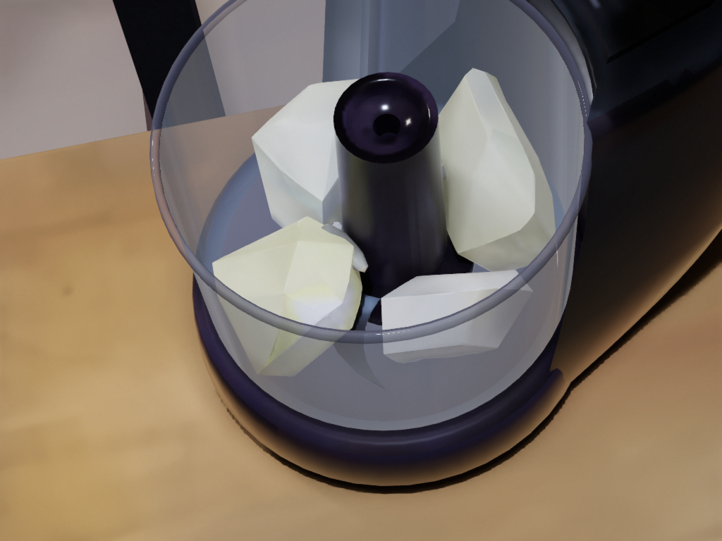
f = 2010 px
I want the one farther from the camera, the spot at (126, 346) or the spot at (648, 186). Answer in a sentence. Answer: Of the pair the spot at (126, 346) and the spot at (648, 186), the one farther out is the spot at (126, 346).
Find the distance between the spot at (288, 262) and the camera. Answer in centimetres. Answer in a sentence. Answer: The image puts the spot at (288, 262) at a depth of 48.5 cm.
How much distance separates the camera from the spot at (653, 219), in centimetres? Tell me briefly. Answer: The depth at the spot at (653, 219) is 48.3 cm.
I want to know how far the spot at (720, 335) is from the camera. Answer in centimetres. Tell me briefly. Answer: The depth at the spot at (720, 335) is 53.5 cm.
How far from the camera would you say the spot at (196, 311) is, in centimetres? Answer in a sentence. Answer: By my estimate, the spot at (196, 311) is 52.1 cm from the camera.
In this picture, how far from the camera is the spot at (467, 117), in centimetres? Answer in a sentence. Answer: The camera sees the spot at (467, 117) at a depth of 49.1 cm.
